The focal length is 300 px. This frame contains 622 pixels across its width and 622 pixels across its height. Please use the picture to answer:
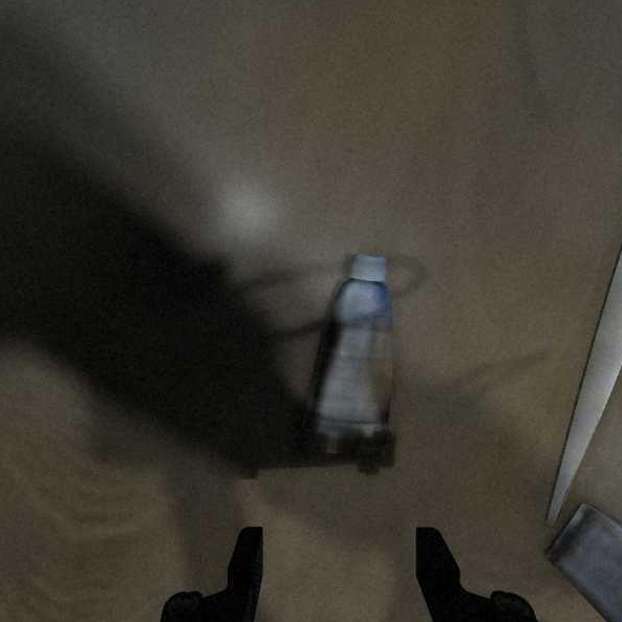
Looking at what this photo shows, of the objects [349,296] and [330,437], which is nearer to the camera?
[349,296]

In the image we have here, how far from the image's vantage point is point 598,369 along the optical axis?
14.8cm

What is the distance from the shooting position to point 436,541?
10.1cm

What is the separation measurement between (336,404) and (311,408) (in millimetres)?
13

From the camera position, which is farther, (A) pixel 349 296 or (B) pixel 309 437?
(B) pixel 309 437

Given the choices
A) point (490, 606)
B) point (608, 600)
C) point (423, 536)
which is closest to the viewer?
point (490, 606)

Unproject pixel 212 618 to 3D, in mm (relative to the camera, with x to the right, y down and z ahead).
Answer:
(-26, 83, 81)

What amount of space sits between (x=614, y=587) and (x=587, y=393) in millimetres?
90

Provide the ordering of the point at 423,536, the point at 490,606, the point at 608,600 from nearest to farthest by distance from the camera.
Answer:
1. the point at 490,606
2. the point at 423,536
3. the point at 608,600

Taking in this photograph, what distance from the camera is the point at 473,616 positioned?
79mm

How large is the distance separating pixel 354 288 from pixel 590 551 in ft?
0.614

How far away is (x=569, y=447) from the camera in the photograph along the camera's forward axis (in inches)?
6.13

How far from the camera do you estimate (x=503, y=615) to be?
3.00 inches

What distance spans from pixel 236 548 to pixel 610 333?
19.4cm

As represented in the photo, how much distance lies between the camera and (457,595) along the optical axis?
3.34 inches

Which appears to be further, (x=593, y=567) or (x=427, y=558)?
(x=593, y=567)

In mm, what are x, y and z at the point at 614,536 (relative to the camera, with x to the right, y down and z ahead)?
(155, 114, 145)

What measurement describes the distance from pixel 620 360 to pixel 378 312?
129 mm

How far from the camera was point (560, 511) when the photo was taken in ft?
0.525

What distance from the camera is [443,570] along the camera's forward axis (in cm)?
9.0

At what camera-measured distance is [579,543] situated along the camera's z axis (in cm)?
15.5

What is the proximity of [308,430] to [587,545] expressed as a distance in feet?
0.526

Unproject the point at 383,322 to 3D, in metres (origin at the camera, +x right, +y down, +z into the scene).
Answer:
(0.034, 0.005, 0.131)
